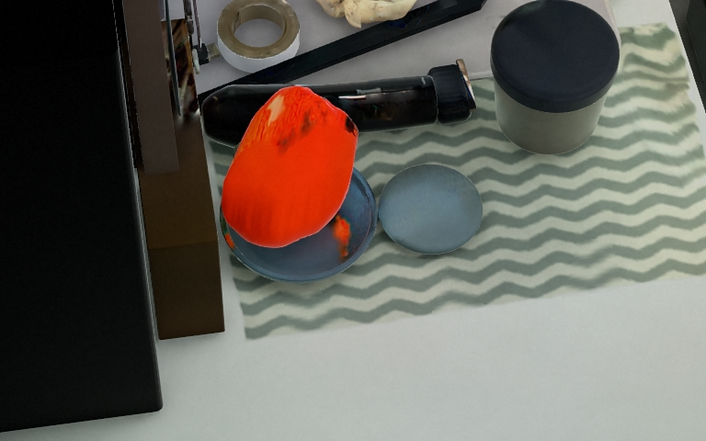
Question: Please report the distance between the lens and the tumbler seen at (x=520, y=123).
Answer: 5.0 feet or so.

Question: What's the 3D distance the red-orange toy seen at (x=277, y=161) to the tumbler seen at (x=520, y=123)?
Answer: Around 0.6 feet, point to point.

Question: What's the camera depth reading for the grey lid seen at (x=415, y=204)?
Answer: It's roughly 5.0 feet from the lens.

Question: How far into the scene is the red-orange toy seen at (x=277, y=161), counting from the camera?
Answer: 4.8 feet or so.

